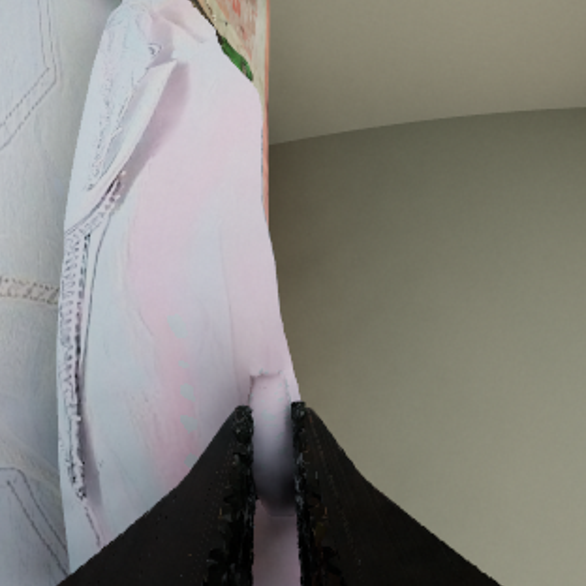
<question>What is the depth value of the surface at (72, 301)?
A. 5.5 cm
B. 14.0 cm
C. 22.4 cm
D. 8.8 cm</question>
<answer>B. 14.0 cm</answer>
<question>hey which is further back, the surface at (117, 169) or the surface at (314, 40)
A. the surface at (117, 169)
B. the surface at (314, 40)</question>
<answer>B. the surface at (314, 40)</answer>
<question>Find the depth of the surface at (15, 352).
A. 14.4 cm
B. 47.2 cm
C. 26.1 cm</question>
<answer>A. 14.4 cm</answer>
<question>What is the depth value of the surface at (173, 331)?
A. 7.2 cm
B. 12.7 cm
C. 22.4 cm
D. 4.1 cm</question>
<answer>B. 12.7 cm</answer>
